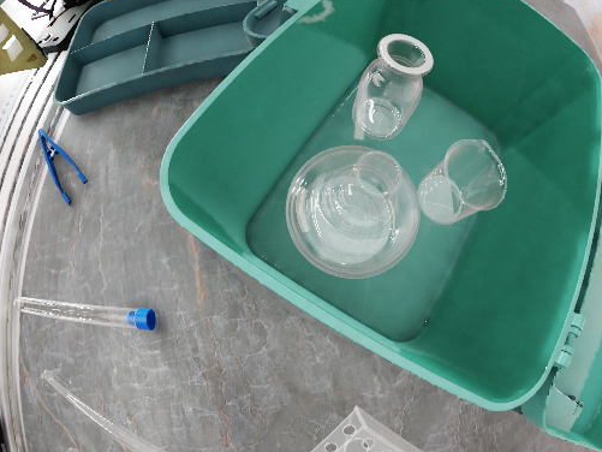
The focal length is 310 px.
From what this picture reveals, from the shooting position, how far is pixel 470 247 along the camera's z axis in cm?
19.7

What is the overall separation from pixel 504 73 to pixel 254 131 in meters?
0.189

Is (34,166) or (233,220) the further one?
(34,166)

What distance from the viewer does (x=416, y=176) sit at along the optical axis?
220 millimetres

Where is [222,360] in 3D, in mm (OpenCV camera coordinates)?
(-55, 92, 194)

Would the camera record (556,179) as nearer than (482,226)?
Yes

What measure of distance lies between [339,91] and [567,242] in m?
0.185

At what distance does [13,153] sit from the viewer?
8.98 inches

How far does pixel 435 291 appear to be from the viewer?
0.202 m

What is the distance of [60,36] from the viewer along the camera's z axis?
234mm

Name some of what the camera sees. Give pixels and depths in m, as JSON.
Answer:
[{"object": "dark teal divided tray", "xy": [183, 7], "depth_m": 0.261}, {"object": "clear glass beaker", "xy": [460, 172], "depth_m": 0.203}, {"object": "clear bottle", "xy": [379, 112], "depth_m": 0.187}, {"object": "clear glass flask", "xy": [363, 201], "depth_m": 0.131}]

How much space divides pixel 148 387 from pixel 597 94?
35.9cm

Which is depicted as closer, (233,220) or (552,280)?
(552,280)

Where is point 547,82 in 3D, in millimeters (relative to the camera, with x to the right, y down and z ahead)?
(173, -103, 150)

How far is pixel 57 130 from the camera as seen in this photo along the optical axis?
0.803 feet

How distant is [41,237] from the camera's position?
0.210 metres

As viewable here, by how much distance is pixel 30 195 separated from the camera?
236mm

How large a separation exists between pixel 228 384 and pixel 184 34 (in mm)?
314
